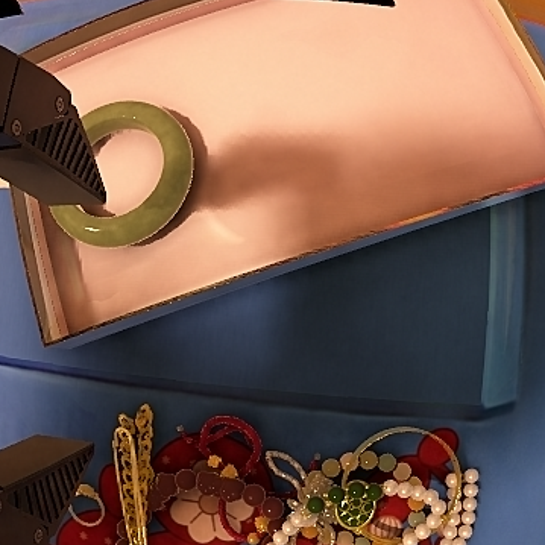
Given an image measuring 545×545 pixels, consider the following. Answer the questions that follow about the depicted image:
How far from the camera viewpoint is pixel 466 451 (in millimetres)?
227

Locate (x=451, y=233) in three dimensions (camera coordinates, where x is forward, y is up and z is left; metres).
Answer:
(0.246, 0.022, -0.094)

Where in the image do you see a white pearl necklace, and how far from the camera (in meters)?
[363,501], 0.207 meters

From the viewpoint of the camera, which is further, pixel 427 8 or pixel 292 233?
pixel 427 8

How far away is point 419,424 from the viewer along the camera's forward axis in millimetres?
230

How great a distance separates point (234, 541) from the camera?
0.734 ft

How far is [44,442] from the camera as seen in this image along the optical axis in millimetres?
166

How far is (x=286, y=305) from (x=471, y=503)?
14.0 centimetres

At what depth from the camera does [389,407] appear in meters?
0.233

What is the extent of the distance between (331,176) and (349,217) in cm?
2.4

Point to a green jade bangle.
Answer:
(167, 125)

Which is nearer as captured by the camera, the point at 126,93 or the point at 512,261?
the point at 512,261

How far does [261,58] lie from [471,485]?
260 mm

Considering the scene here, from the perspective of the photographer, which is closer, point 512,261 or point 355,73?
point 512,261

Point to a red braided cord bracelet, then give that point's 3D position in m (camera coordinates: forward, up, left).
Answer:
[216,462], at (0.225, -0.092, 0.028)

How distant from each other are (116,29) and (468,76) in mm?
210

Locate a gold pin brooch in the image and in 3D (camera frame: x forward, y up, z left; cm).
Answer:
[135, 466], at (21.7, -9.3, 6.7)

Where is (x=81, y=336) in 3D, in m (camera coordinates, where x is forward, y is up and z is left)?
(0.220, -0.029, 0.091)

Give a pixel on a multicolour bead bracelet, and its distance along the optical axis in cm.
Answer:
[381,462], 22.0 cm

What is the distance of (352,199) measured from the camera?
0.819 feet

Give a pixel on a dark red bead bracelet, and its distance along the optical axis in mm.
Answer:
[274, 506], 211 mm

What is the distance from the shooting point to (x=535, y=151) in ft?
0.824

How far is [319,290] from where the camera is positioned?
0.244 meters
